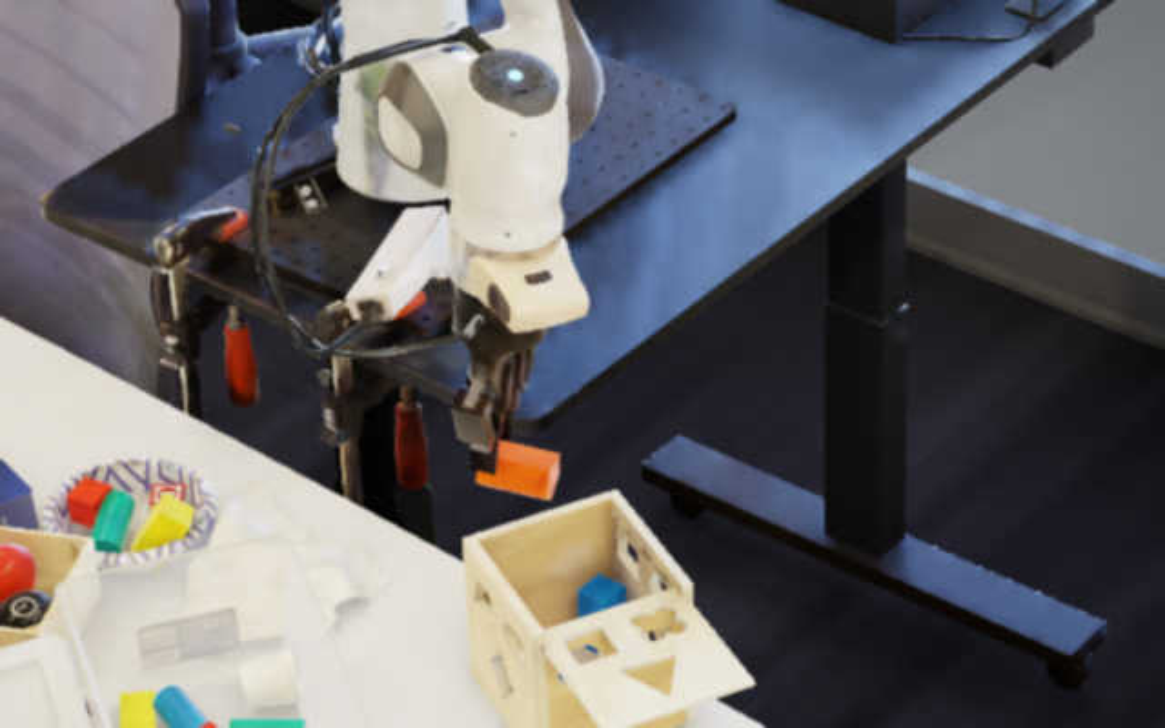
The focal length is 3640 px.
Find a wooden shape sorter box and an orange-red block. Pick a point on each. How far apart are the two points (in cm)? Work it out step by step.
Wooden shape sorter box: at (526, 648), depth ≈ 287.0 cm
Orange-red block: at (521, 466), depth ≈ 288.8 cm
Difference across the image ≈ 14.3 cm
Depth difference = 288.8 - 287.0 = 1.8 cm
Straight-line distance = √(difference across the image² + depth difference²) = √(14.3² + 1.8²) = 14.4 cm
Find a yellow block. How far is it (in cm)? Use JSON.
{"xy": [155, 530], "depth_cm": 312.1}
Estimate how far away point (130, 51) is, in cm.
359.1
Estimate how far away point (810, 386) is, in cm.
463.2
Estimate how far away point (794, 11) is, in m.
3.609
